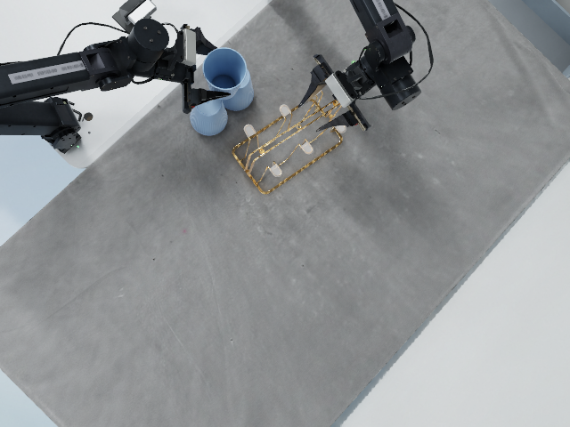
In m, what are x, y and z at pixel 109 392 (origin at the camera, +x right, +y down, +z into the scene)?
(-0.368, 0.376, 1.217)

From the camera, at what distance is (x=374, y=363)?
1.29 m

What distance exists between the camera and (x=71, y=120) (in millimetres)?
1143

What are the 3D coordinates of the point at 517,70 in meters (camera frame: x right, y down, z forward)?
(0.567, -0.350, 1.423)

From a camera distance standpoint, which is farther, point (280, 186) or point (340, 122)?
point (280, 186)

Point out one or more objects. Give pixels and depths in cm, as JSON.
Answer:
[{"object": "gold wire cup holder", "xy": [285, 108], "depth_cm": 119.5}]

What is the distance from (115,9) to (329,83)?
0.59 metres

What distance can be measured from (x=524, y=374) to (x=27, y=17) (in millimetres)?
1219

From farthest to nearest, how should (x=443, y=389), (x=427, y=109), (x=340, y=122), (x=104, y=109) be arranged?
(x=427, y=109), (x=104, y=109), (x=340, y=122), (x=443, y=389)

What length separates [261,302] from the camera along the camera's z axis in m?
1.28

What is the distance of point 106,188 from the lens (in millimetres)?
1272

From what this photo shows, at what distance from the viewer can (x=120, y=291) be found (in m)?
1.25

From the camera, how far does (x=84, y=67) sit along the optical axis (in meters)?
0.97

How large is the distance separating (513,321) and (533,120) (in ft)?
2.04

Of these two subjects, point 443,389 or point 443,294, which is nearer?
point 443,389

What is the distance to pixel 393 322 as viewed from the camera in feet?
4.28

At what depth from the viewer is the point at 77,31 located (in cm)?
130.0

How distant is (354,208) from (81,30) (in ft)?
2.40
